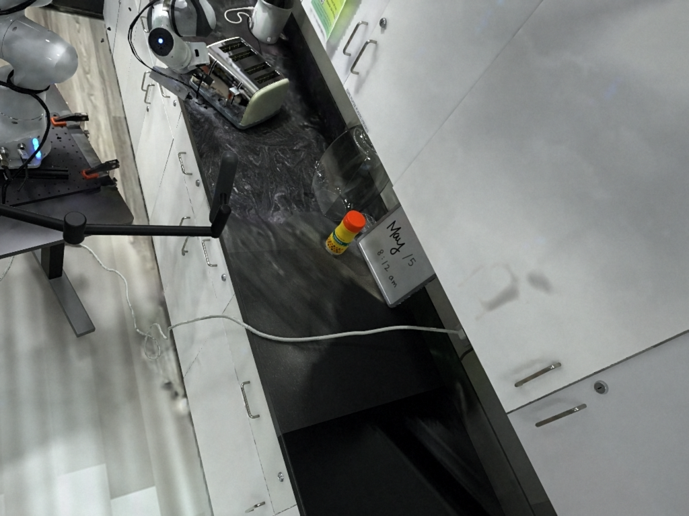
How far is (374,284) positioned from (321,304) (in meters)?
0.242

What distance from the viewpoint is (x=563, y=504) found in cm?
92.4

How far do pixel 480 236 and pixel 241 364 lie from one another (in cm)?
82.3

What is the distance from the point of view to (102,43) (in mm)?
2922

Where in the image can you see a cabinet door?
(430,60)

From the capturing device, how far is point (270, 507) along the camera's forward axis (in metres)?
1.350

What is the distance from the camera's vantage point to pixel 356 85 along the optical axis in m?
1.381

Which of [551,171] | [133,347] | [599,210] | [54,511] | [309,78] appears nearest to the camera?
[599,210]

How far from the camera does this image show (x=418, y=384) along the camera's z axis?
1.543 metres

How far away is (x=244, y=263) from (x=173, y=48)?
635 millimetres

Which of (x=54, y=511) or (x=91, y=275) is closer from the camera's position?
(x=54, y=511)

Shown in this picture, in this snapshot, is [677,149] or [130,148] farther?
[130,148]

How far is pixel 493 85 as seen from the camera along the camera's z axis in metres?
0.992

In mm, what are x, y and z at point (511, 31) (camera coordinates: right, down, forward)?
(327, -446, 955)

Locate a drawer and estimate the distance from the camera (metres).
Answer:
[276,463], 1.303 metres

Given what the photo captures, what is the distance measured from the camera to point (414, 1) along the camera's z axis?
46.14 inches

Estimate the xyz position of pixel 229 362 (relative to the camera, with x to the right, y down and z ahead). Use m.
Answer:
(-0.363, 0.331, 1.538)

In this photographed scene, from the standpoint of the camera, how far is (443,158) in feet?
3.661

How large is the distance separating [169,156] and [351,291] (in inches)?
38.16
